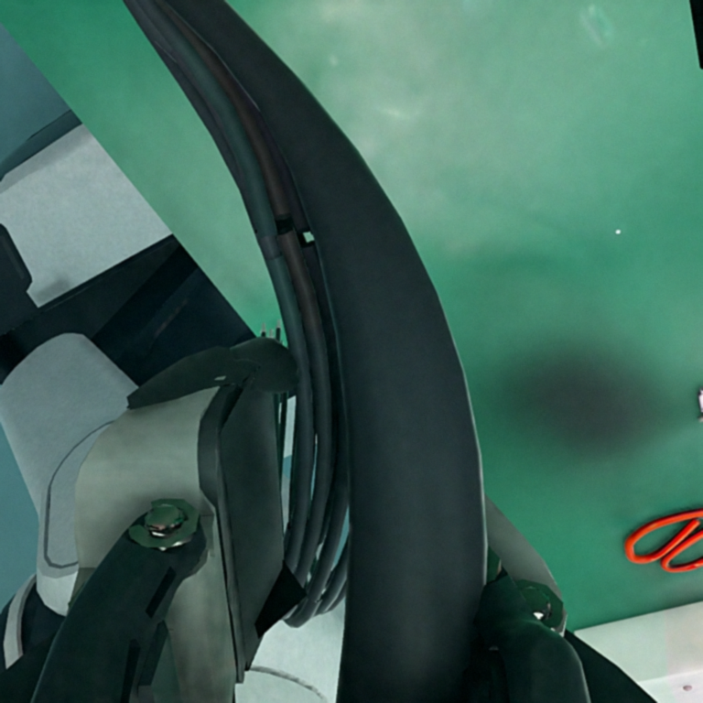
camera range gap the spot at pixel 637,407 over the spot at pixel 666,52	15.2 cm.
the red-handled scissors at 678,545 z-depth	57.5 cm.
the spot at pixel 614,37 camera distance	32.2 cm.
